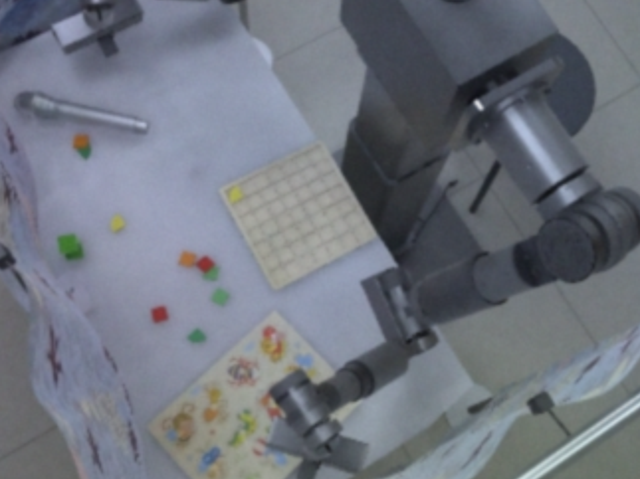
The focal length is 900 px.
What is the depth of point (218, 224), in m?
1.688
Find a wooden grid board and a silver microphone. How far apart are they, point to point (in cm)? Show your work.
Wooden grid board: at (310, 189), depth: about 172.3 cm
Silver microphone: at (113, 119), depth: about 167.8 cm
Difference across the image: about 38.1 cm
Depth difference = 172.3 - 167.8 = 4.5 cm
Straight-line distance = sqrt(difference across the image^2 + depth difference^2) = sqrt(38.1^2 + 4.5^2) = 38.4 cm
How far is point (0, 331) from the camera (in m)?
2.294
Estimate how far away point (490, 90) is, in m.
1.267
